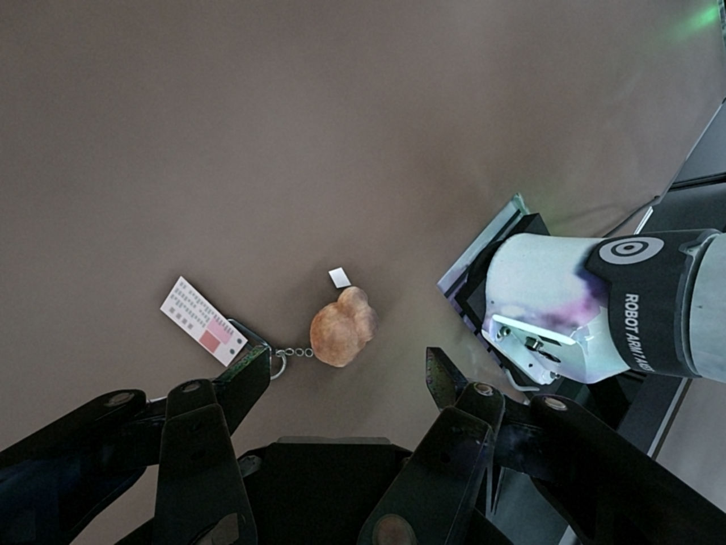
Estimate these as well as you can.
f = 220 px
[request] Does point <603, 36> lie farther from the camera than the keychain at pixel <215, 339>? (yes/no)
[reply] Yes
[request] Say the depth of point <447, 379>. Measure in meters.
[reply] 0.089 m
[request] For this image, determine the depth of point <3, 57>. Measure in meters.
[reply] 0.143 m
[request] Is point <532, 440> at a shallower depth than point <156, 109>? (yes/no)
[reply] Yes
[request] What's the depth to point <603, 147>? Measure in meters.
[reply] 0.389 m
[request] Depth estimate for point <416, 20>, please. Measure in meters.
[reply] 0.246 m
